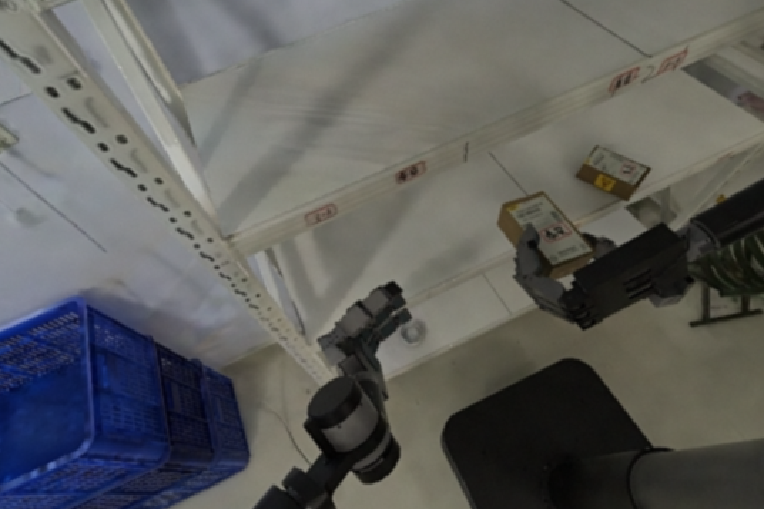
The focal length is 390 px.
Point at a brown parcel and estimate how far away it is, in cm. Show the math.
Position in the image: (610, 166)
Edges: (605, 190), (620, 155)
Size in pixels = √((620 - 605)² + (190 - 155)²) = 38 px
Physical size ≈ 10.0 cm
Distance = focal length × physical size / size in pixels = 390 × 10.0 / 38 = 102.6 cm
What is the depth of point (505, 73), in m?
0.64
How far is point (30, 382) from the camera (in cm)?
128.6
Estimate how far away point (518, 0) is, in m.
0.74
